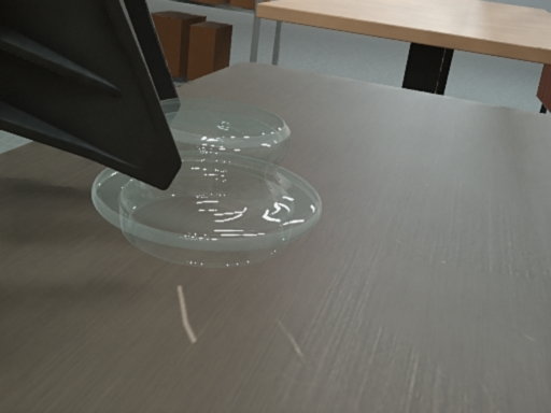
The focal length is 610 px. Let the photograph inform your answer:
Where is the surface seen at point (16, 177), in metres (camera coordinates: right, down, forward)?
(-0.123, -0.014, 0.287)

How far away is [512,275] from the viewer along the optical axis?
256mm

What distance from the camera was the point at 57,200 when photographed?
27.0cm

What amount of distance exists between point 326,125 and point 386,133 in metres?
0.044

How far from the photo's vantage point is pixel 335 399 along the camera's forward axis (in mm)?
172

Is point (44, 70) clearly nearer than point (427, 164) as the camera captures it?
Yes

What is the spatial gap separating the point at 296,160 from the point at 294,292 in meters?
0.149

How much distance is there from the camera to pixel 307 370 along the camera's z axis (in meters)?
0.182

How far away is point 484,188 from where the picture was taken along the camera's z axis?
1.161 feet

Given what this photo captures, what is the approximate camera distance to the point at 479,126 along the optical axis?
0.493 m

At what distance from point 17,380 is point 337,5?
4.511ft

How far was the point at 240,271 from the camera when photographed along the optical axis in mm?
232

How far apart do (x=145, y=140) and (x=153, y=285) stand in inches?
2.05

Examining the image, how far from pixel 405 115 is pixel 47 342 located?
379 millimetres

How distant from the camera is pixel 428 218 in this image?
302 millimetres

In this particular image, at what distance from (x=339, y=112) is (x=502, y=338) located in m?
0.296

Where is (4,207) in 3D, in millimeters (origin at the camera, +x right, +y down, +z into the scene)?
(-115, 0, 258)

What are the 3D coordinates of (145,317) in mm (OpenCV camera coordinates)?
(-42, 36, 197)

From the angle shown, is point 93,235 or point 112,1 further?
point 93,235

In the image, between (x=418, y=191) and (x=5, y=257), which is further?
(x=418, y=191)

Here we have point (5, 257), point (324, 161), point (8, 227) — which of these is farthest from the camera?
point (324, 161)

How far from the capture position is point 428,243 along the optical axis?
275 mm

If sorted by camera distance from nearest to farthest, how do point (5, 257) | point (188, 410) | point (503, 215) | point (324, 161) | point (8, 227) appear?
1. point (188, 410)
2. point (5, 257)
3. point (8, 227)
4. point (503, 215)
5. point (324, 161)
